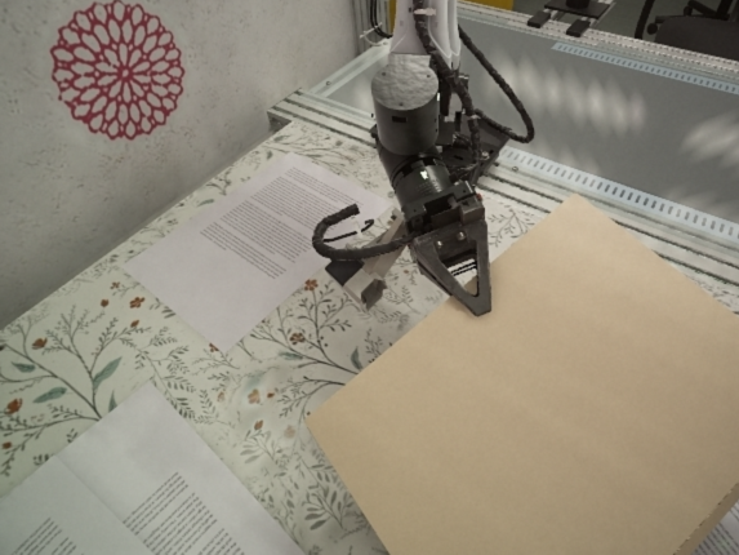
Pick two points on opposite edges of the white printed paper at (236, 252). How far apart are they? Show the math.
Actual size ≈ 29.4 cm
Edges: (172, 310), (329, 170)
Size in the image = √((329 − 172)² + (310 − 170)²) = 210 px
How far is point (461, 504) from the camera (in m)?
0.337
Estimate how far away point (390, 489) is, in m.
0.347
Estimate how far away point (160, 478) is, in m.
0.434
